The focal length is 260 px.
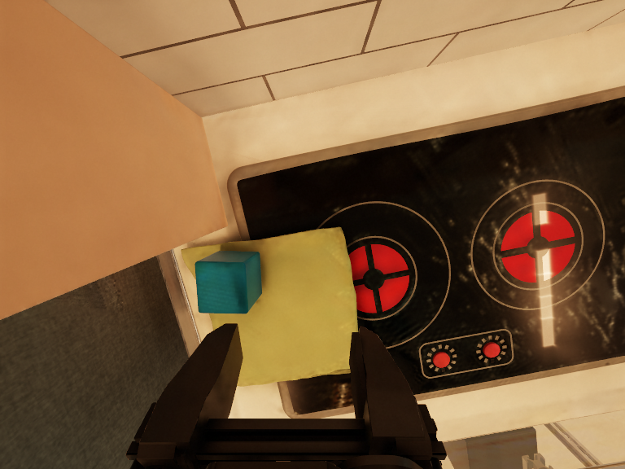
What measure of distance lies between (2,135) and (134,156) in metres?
0.039

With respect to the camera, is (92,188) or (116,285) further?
(116,285)

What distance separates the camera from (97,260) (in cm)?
7.1

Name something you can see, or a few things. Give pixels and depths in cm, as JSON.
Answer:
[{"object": "blue block", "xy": [237, 276], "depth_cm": 14.2}]

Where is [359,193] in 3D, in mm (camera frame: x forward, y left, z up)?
(172, -31, 27)

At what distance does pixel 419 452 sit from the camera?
7.4 cm

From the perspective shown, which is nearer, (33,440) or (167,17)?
(167,17)

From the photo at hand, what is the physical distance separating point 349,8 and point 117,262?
0.116 m

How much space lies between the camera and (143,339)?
32.0 cm

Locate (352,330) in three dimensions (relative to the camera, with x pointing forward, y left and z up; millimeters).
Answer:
(180, -28, -67)

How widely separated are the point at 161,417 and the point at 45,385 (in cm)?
22.8

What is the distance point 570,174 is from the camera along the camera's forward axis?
0.170m

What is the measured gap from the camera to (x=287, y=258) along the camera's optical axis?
0.563 feet

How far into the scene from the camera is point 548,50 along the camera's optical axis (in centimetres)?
16.2

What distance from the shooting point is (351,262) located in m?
0.179

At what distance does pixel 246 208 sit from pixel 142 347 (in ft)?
0.872

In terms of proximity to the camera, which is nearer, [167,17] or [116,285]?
[167,17]

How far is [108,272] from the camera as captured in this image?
0.246 ft
